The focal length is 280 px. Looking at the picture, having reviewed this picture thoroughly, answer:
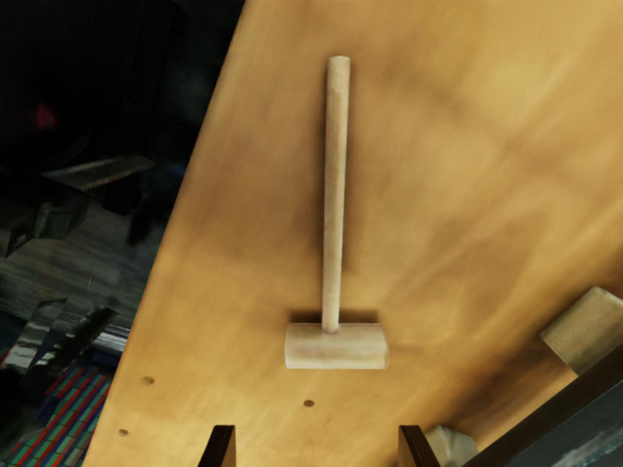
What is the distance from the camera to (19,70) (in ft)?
0.645

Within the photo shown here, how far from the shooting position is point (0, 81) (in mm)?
189

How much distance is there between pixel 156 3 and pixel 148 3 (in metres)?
0.016

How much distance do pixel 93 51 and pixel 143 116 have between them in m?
0.521

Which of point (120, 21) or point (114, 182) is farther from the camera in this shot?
point (114, 182)

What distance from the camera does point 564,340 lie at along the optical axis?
18.5 cm

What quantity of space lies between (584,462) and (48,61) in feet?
1.504

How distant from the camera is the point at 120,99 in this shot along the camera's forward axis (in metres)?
0.313

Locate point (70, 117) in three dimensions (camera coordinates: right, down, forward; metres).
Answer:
(-0.221, -0.106, 0.257)

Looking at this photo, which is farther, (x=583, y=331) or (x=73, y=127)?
(x=73, y=127)

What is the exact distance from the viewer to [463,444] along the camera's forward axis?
0.783 feet

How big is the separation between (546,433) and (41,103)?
41.7 centimetres

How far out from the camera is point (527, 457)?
17.0 cm

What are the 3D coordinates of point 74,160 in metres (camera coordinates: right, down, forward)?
(-0.241, -0.075, 0.287)

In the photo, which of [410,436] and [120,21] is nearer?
[410,436]

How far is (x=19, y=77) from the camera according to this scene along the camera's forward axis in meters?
0.199

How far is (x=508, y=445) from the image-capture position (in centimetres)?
17.6
